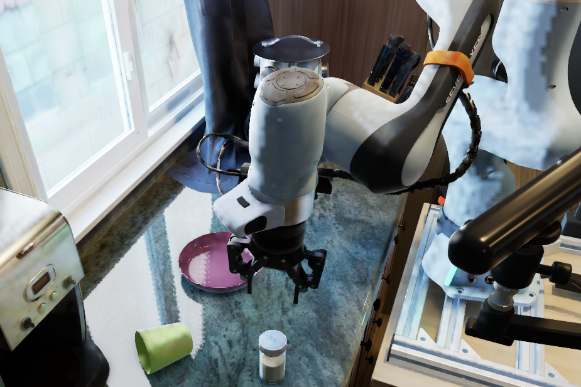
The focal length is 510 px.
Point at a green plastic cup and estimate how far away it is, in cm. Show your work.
Location: (161, 342)
Edges: (158, 326), (170, 363)
Size in pixels = sqrt((170 - 158)^2 + (363 - 326)^2) = 39 px
True size ≈ 6.8 cm
Distance = focal length * true size / size in pixels = 510 * 6.8 / 39 = 88.9 cm
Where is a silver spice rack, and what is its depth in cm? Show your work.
Location: (282, 50)
Edges: (256, 56), (329, 50)
Size in pixels = sqrt((329 - 256)^2 + (56 - 50)^2) = 73 px
True size ≈ 16.9 cm
Distance = focal length * true size / size in pixels = 510 * 16.9 / 73 = 118.1 cm
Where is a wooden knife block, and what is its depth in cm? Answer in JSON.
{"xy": [382, 88], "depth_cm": 131.0}
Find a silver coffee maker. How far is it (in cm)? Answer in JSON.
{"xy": [2, 339], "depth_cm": 65.0}
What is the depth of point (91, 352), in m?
0.900
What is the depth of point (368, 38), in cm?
152.0
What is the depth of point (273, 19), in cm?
159.8
